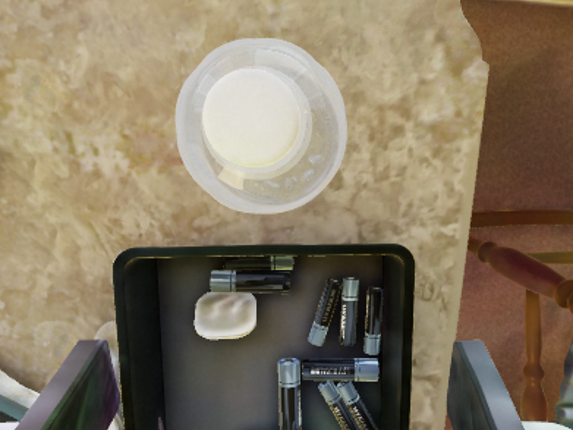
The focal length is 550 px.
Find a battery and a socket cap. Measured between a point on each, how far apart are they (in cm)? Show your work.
Battery: pixel (345, 369), depth: about 35.5 cm
Socket cap: pixel (238, 307), depth: about 34.7 cm
Offset in the image plane: about 7.8 cm
Depth offset = 35.5 - 34.7 = 0.8 cm
Straight-line distance = sqrt(offset in the image plane^2 + depth offset^2) = sqrt(7.8^2 + 0.8^2) = 7.8 cm
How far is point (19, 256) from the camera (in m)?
0.357
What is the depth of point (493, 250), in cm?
75.5
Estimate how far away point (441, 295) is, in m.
0.370
